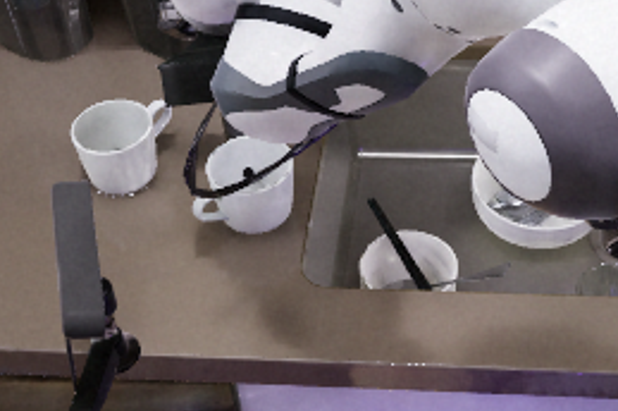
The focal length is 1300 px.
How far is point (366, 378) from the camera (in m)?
1.250
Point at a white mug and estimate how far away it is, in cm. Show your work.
Location: (130, 154)
Edges: (121, 100), (121, 198)
Apparent size = 198 - 100 = 98 px
Actual size ≈ 10.8 cm
Distance from the camera = focal length * actual size / apparent size = 1300 * 10.8 / 98 = 143.3 cm
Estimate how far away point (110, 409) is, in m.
1.351
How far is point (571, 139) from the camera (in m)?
0.660
